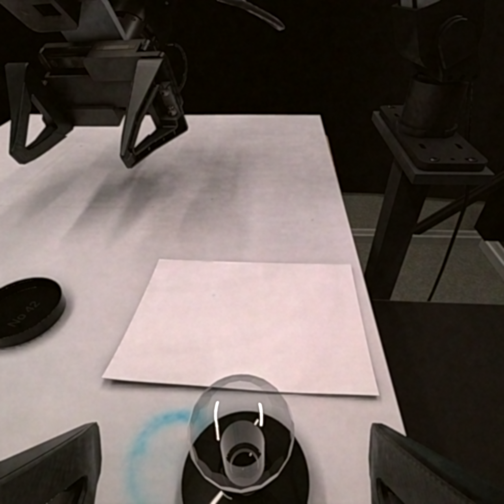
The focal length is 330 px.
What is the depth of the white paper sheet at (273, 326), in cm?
20.9
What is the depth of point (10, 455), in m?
0.158
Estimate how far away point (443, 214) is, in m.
1.342
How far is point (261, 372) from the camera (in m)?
0.187
